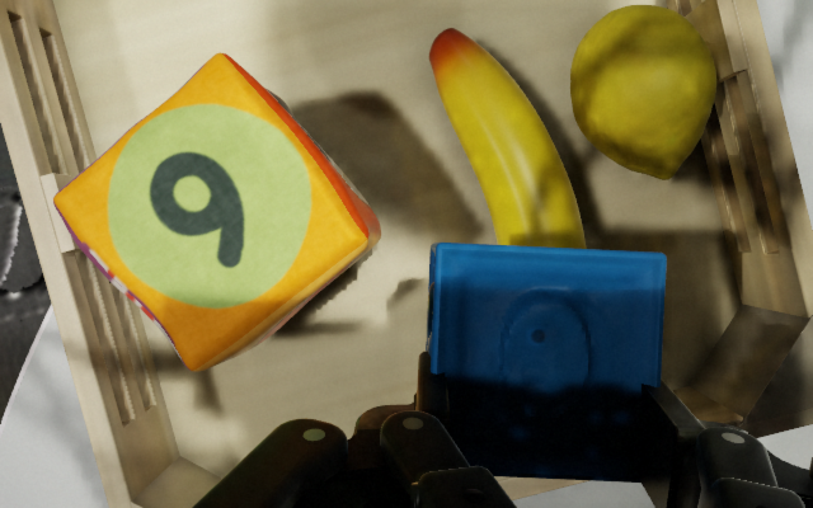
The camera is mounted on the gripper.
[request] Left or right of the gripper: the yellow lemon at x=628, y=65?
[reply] Right, I think.
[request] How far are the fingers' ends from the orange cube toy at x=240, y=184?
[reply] About 11.0 centimeters from the orange cube toy at x=240, y=184.
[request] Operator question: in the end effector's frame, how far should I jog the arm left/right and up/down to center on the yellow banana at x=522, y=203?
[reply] In the gripper frame, pointing the fingers straight at the yellow banana at x=522, y=203 calls for a shift of 0.9 centimeters to the right and 3.7 centimeters up.
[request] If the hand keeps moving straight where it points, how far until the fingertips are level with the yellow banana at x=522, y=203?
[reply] Still 8.7 centimeters.
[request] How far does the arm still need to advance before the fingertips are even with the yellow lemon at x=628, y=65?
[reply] Something like 7.9 centimeters.
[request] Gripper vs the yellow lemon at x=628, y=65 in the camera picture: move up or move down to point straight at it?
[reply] Up, as the camera sees it.
